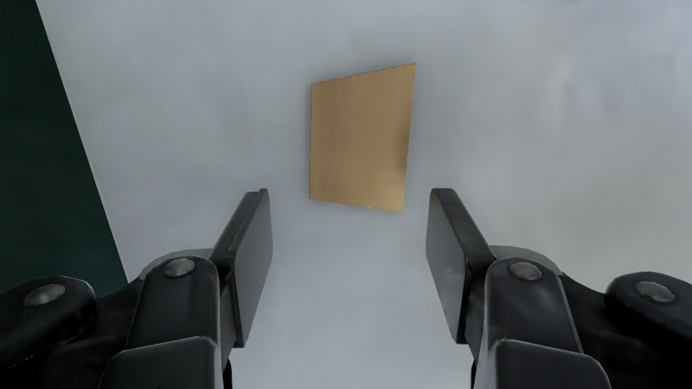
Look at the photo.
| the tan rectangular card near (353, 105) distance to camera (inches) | 5 |
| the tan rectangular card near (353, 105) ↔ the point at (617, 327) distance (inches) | 4 |
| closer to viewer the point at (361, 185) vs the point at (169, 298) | point at (169, 298) |
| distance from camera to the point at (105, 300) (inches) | 3 |
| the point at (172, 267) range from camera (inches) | 3 |
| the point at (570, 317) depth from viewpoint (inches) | 2 |
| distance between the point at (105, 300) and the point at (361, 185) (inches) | 3 |
